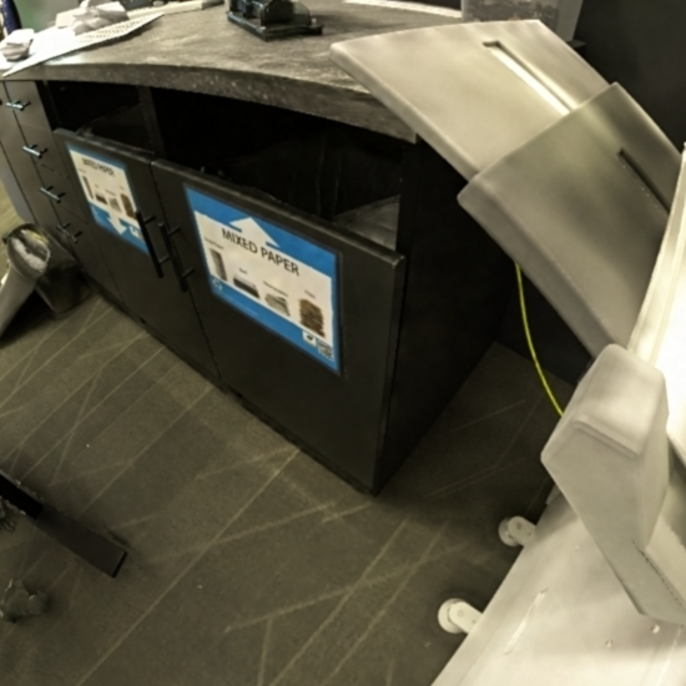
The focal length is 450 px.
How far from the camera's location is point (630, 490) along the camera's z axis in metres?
0.129

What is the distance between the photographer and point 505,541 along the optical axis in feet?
2.940

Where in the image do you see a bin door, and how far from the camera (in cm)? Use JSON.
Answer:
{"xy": [137, 253], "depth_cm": 92.2}

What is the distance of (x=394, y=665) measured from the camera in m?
0.738

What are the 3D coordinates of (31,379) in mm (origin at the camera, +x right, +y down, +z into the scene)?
(-998, 98, 1218)

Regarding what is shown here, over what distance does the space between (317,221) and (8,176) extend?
168.6 cm

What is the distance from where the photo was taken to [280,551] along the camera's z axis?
90.2cm

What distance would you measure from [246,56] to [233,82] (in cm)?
5.4

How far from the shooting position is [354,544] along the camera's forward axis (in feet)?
2.991

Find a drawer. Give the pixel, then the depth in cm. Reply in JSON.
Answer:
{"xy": [35, 105], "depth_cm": 80.0}

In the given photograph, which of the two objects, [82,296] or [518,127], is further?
[82,296]

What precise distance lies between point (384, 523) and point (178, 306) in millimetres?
660

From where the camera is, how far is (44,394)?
1.180 m

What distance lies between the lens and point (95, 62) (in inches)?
20.67

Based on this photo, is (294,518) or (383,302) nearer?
(383,302)

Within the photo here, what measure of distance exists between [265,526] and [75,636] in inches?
21.09

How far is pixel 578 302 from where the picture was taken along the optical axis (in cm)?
16.7

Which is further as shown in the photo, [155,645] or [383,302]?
[155,645]

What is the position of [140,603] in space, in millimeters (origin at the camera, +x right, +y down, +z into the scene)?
(-449, 564, 813)
